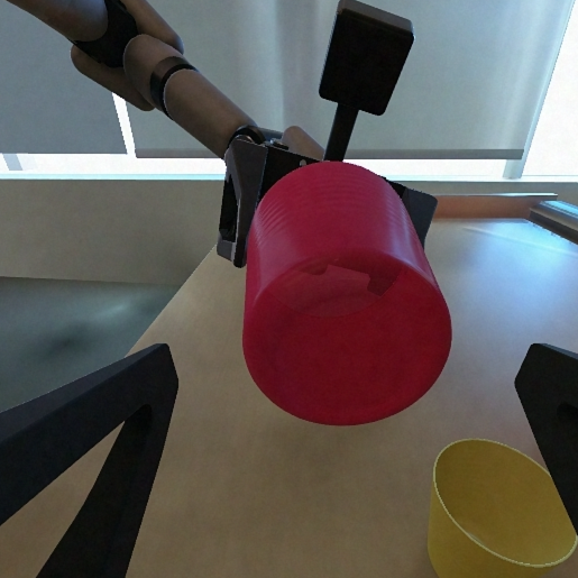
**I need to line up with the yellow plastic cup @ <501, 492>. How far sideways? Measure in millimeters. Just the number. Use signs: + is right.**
129

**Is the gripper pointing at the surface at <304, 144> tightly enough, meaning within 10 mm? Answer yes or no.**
no

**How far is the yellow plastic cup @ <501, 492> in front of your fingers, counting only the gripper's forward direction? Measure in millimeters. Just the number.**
67

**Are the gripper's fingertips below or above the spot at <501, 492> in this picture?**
above

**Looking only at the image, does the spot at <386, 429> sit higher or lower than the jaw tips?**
lower

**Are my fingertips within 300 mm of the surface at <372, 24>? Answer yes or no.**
yes

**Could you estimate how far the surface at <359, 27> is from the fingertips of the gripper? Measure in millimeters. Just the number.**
175

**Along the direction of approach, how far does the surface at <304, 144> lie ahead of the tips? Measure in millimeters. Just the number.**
234

